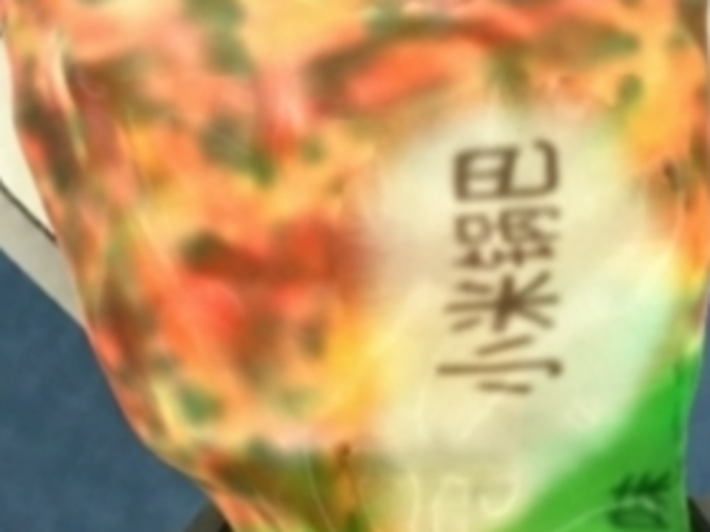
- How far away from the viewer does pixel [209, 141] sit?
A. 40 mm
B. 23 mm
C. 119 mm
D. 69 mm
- C
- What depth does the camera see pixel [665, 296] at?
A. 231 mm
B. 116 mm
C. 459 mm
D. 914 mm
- B
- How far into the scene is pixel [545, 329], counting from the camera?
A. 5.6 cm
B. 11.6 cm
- B
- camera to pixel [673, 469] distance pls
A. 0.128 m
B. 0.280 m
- A
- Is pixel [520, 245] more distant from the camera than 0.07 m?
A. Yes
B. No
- A
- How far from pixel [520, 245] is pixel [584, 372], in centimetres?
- 1.9 cm
